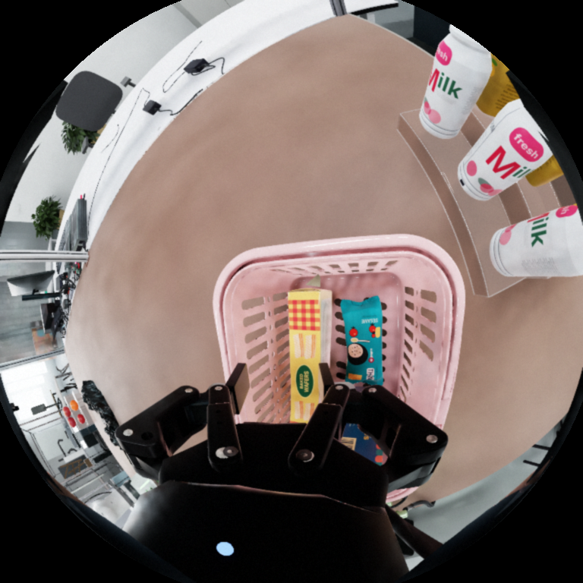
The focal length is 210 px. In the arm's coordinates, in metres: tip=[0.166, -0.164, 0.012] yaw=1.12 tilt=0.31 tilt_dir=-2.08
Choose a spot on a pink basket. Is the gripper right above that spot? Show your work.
Pink basket: at (246, 280)
Where the gripper would land: (305, 348)
Gap right in the image ~ -0.041 m
Gap up in the image ~ 0.073 m
Image right, in the arm's axes = (cos(yaw), sin(yaw)) = (cos(1.12), sin(1.12)) = (0.436, 0.900)
Image up, in the arm's axes = (-sin(yaw), cos(yaw)) = (-0.900, 0.436)
Move = gap right * image right + gap up * image up = -0.041 * (0.436, 0.900) + 0.073 * (-0.900, 0.436) = (-0.084, -0.005) m
New position = tip + move = (0.166, -0.164) + (-0.084, -0.005) = (0.082, -0.169) m
Distance to move = sqrt((-0.084)**2 + (-0.005)**2) = 0.084 m
Lined up (within 0.02 m)? 0.084 >= 0.02, so no
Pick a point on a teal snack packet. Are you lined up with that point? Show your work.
Teal snack packet: at (359, 362)
Where the gripper would land: (305, 348)
Gap right in the image ~ 0.057 m
Gap up in the image ~ -0.036 m
Image right, in the arm's axes = (cos(yaw), sin(yaw)) = (cos(1.12), sin(1.12)) = (0.436, 0.900)
Image up, in the arm's axes = (-sin(yaw), cos(yaw)) = (-0.900, 0.436)
Move = gap right * image right + gap up * image up = 0.057 * (0.436, 0.900) + (-0.036) * (-0.900, 0.436) = (0.057, 0.036) m
New position = tip + move = (0.166, -0.164) + (0.057, 0.036) = (0.223, -0.128) m
Distance to move = sqrt(0.057**2 + 0.036**2) = 0.067 m
Lined up (within 0.02 m)? 0.067 >= 0.02, so no
